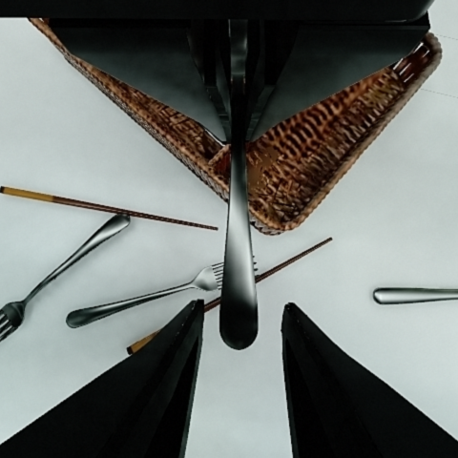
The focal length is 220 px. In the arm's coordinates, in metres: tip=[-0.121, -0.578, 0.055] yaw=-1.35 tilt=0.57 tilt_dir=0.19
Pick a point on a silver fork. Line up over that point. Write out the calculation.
Silver fork: pixel (14, 314)
Going straight down, the gripper lands at: (239, 281)
Error right in the picture ≈ -0.219 m
Error up in the picture ≈ -0.040 m
Picture right, in the arm's axes = (cos(yaw), sin(yaw)) = (cos(-1.35), sin(-1.35)) = (0.219, -0.976)
Picture up, in the arm's axes = (-sin(yaw), cos(yaw)) = (0.976, 0.219)
Move = error right · picture right + error up · picture up = -0.219 · (0.219, -0.976) + (-0.040) · (0.976, 0.219) = (-0.087, 0.205) m
Target = tip + move = (-0.121, -0.578) + (-0.087, 0.205) = (-0.208, -0.373) m
Length of the move = √((-0.087)² + 0.205²) = 0.223 m
Lined up to begin with (within 0.02 m)? 0.223 ≥ 0.02, so no
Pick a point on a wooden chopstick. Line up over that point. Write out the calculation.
Wooden chopstick: pixel (87, 204)
Going straight down, the gripper lands at: (239, 281)
Error right in the picture ≈ -0.159 m
Error up in the picture ≈ 0.071 m
Picture right, in the arm's axes = (cos(yaw), sin(yaw)) = (cos(-1.35), sin(-1.35)) = (0.219, -0.976)
Picture up, in the arm's axes = (-sin(yaw), cos(yaw)) = (0.976, 0.219)
Move = error right · picture right + error up · picture up = -0.159 · (0.219, -0.976) + 0.071 · (0.976, 0.219) = (0.034, 0.171) m
Target = tip + move = (-0.121, -0.578) + (0.034, 0.171) = (-0.087, -0.407) m
Length of the move = √(0.034² + 0.171²) = 0.174 m
Lined up to begin with (within 0.02 m)? 0.174 ≥ 0.02, so no
